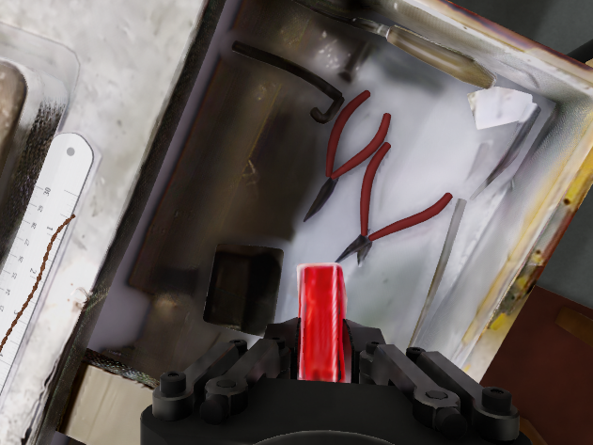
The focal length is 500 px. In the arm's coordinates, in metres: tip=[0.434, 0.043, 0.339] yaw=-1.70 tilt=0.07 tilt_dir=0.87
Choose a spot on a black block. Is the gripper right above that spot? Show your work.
Black block: at (246, 311)
Spot straight below the gripper: (332, 252)
Offset right in the image ≈ -0.080 m
Offset up in the image ≈ -0.058 m
Image right, in the arm's axes = (cos(yaw), sin(yaw)) = (cos(-1.70), sin(-1.70)) = (-0.129, -0.992)
Image up, in the arm's axes = (-sin(yaw), cos(yaw)) = (0.992, -0.129)
Move = offset right × image right + offset up × image up = -0.080 × (-0.129, -0.992) + (-0.058) × (0.992, -0.129) = (-0.047, 0.087) m
New position = tip + move = (0.434, 0.043) + (-0.047, 0.087) = (0.387, 0.130) m
Length of the move = √((-0.047)² + 0.087²) = 0.099 m
Lined up (within 0.02 m)? 0.099 ≥ 0.02, so no
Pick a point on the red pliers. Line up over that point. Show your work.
Red pliers: at (372, 147)
Spot straight below the gripper: (332, 252)
Offset right in the image ≈ 0.035 m
Offset up in the image ≈ 0.101 m
Image right, in the arm's axes = (cos(yaw), sin(yaw)) = (cos(-1.70), sin(-1.70)) = (-0.129, -0.992)
Image up, in the arm's axes = (-sin(yaw), cos(yaw)) = (0.992, -0.129)
Move = offset right × image right + offset up × image up = 0.035 × (-0.129, -0.992) + 0.101 × (0.992, -0.129) = (0.096, -0.048) m
New position = tip + move = (0.434, 0.043) + (0.096, -0.048) = (0.530, -0.005) m
Length of the move = √(0.096² + (-0.048)²) = 0.107 m
Lined up before the move (within 0.02 m)? 0.107 ≥ 0.02, so no
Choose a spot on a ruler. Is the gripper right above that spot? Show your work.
Ruler: at (63, 175)
Spot straight below the gripper: (332, 252)
Offset right in the image ≈ -0.138 m
Offset up in the image ≈ 0.068 m
Image right, in the arm's axes = (cos(yaw), sin(yaw)) = (cos(-1.70), sin(-1.70)) = (-0.129, -0.992)
Image up, in the arm's axes = (-sin(yaw), cos(yaw)) = (0.992, -0.129)
Move = offset right × image right + offset up × image up = -0.138 × (-0.129, -0.992) + 0.068 × (0.992, -0.129) = (0.085, 0.128) m
New position = tip + move = (0.434, 0.043) + (0.085, 0.128) = (0.519, 0.171) m
Length of the move = √(0.085² + 0.128²) = 0.154 m
Lined up (within 0.02 m)? 0.154 ≥ 0.02, so no
